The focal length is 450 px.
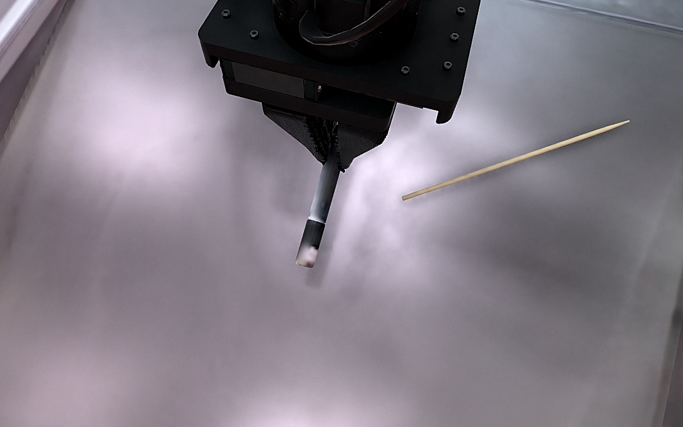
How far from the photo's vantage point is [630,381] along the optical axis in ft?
0.855

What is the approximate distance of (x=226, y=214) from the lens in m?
0.303

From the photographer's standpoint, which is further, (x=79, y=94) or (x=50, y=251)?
(x=79, y=94)

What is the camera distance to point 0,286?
30.8 cm

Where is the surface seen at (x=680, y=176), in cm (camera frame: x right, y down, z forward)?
(20.8, -2.3, 28.0)

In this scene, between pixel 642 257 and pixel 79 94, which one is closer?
pixel 642 257

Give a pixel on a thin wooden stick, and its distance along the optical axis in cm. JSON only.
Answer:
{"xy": [535, 152], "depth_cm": 28.7}

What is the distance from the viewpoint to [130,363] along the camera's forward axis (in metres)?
0.290

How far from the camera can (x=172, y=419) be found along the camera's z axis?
0.921 ft

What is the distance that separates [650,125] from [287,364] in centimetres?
27.3

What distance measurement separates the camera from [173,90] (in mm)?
324

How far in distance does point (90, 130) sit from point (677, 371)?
40.3 centimetres

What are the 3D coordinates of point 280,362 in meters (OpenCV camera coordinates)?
(-0.037, 0.092, 0.281)

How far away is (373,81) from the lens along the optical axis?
0.165 m

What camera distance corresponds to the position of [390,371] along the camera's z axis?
0.274m

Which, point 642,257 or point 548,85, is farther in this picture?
point 548,85

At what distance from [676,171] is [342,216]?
20.8 centimetres

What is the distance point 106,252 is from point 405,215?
202 millimetres
